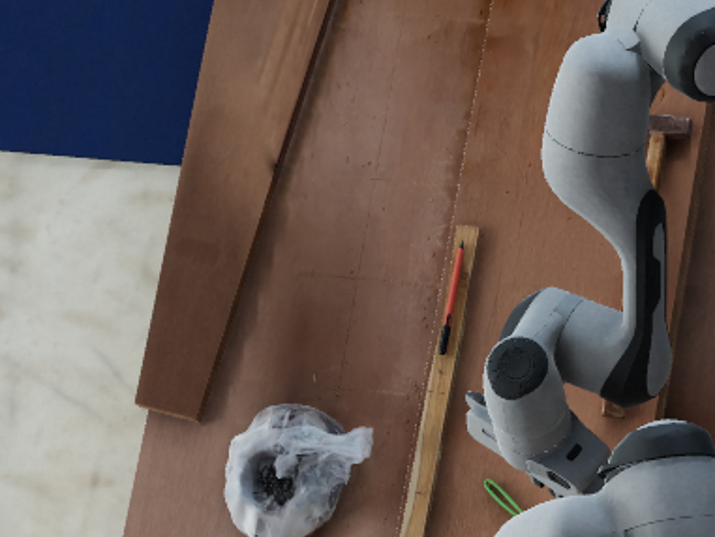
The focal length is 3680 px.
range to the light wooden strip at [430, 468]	14.7 ft
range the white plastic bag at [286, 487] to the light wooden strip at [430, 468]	0.7 ft
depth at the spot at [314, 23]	15.6 ft
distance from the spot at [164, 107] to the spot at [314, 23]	0.9 ft
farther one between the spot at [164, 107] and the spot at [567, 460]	The spot at [164, 107]
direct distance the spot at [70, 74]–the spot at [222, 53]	0.9 ft
